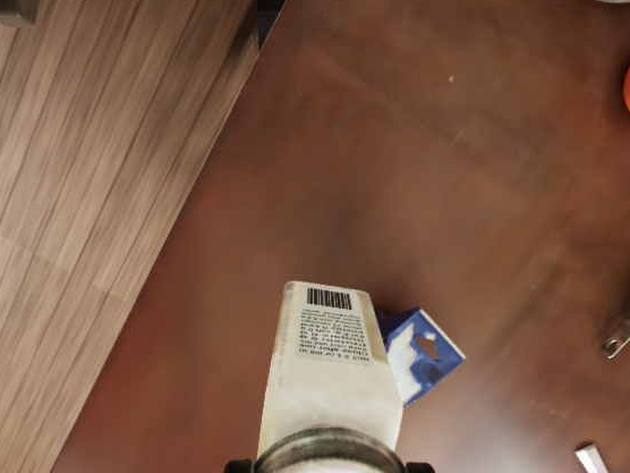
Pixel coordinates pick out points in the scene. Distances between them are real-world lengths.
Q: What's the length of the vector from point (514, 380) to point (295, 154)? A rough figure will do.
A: Approximately 27 cm.
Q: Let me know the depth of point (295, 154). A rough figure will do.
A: Approximately 30 cm.
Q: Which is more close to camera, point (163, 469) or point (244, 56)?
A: Point (163, 469).
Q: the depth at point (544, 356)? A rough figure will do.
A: Approximately 34 cm.
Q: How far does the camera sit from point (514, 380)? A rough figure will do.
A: Approximately 35 cm.
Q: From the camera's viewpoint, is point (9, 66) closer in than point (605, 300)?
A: No.
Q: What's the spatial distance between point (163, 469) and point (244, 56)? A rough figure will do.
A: Approximately 89 cm.
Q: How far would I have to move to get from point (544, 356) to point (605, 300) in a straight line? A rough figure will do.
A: Approximately 7 cm.
